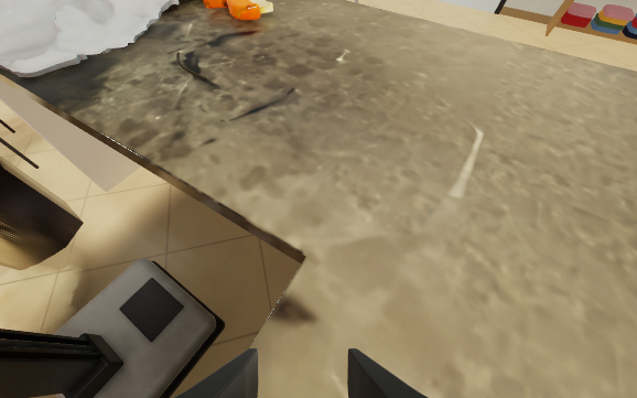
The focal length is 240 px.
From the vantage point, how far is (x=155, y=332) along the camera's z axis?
2.791 feet

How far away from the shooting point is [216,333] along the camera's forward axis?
955 mm

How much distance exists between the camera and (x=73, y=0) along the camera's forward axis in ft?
1.360

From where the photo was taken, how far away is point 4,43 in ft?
1.102

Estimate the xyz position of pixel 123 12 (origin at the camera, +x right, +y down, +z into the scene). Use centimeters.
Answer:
(-34.6, -32.7, 41.6)

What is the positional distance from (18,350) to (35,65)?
25.12 inches

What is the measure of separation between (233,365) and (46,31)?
591 mm

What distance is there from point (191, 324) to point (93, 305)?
1.321 feet

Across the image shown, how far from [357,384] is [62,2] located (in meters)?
0.693

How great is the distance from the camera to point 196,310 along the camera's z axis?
91.5 cm

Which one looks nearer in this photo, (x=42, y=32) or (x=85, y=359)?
(x=42, y=32)

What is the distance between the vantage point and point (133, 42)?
0.376m

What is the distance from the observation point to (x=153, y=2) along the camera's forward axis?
0.432 metres

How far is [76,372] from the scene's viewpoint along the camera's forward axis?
2.175ft

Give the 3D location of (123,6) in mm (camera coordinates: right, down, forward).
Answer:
(-348, -341, 418)

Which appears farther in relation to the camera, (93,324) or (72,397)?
(93,324)

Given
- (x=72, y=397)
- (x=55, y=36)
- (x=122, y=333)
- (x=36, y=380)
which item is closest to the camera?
(x=55, y=36)
